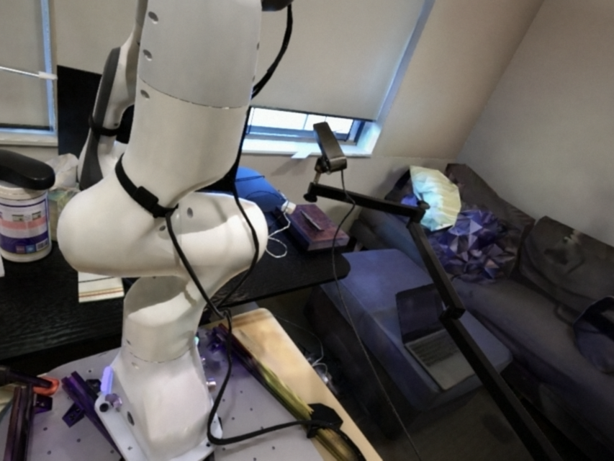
Estimate the distance between the camera and the black glasses case at column 13, row 166. Answer in cm.
Answer:
73.5
From the camera, how far is the white wipes canister at column 19, row 202 in cm?
Answer:
76.2
What's farther from the viewpoint: pixel column 127, row 261 or pixel column 149, row 2?
Answer:
pixel column 127, row 261
How far is pixel column 132, row 57 from me, looking through this camera in cm?
Answer:
45.7
Guess how far pixel column 147, row 424 is from the lens. Answer in cm.
Answer:
50.6
If you measured straight from the black glasses case at column 13, row 166 to the white wipes canister at column 19, row 202 with a ruler, what would you get in cm?
Answer:
8.0
